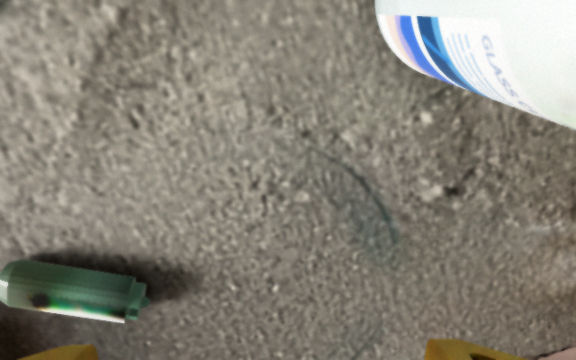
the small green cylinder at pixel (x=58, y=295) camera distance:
239 millimetres
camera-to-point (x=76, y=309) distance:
243 millimetres
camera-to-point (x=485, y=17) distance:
115 millimetres
